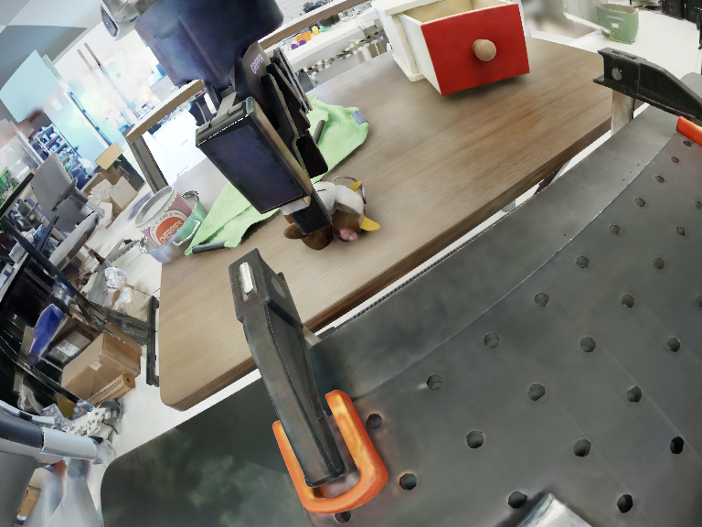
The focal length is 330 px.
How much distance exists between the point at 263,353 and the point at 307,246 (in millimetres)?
169

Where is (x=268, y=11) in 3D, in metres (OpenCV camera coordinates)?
(-0.042, -0.127, 0.131)

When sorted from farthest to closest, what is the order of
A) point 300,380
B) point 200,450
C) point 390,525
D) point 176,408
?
point 176,408 → point 200,450 → point 300,380 → point 390,525

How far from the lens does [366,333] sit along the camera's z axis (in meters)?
0.15

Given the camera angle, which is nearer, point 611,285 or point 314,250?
point 611,285

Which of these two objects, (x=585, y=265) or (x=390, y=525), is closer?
(x=390, y=525)

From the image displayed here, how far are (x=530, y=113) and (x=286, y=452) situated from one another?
0.33 meters

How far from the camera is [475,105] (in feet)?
1.01

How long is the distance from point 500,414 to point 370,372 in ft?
0.19

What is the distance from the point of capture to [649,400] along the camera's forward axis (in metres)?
0.07

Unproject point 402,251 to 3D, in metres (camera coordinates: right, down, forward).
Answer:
(0.035, -0.008, 0.226)

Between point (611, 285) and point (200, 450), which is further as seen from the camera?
point (200, 450)

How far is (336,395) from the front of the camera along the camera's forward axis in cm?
10.9

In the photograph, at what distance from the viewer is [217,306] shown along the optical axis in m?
0.27

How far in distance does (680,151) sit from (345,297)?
235 mm

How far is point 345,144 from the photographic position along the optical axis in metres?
0.35

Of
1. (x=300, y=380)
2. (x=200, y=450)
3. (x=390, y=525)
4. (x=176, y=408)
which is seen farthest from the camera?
(x=176, y=408)

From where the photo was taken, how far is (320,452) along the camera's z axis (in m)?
0.09

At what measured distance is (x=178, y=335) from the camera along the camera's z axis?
265mm

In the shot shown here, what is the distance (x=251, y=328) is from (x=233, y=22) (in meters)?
0.14

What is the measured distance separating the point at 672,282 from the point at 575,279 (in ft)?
0.14

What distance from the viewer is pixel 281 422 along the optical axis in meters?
0.10

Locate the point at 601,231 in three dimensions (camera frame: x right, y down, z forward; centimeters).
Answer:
(10.7, -1.4, 11.4)
